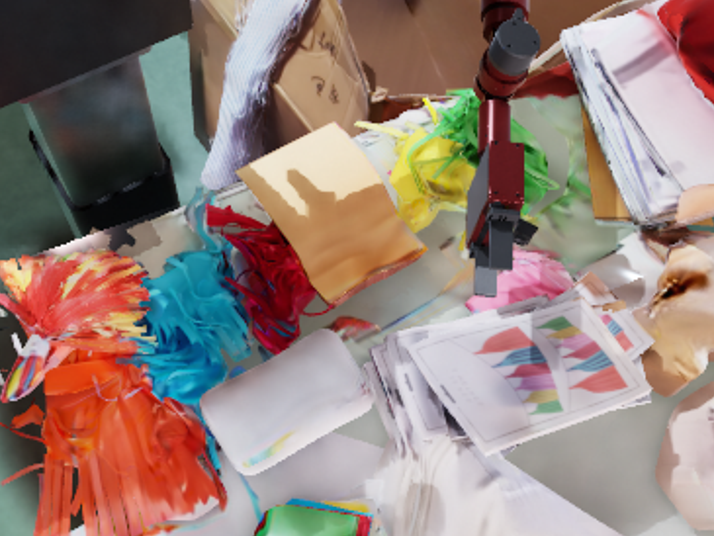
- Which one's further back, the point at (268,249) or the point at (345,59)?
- the point at (345,59)
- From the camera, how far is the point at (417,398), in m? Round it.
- 1.2 m
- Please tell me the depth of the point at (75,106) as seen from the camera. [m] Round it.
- 1.2 m
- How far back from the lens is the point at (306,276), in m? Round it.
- 1.3 m
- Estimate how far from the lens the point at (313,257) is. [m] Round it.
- 1.4 m
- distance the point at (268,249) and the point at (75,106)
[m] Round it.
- 0.3 m
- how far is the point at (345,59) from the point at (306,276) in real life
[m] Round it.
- 0.5 m
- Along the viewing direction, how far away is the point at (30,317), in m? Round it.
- 1.3 m
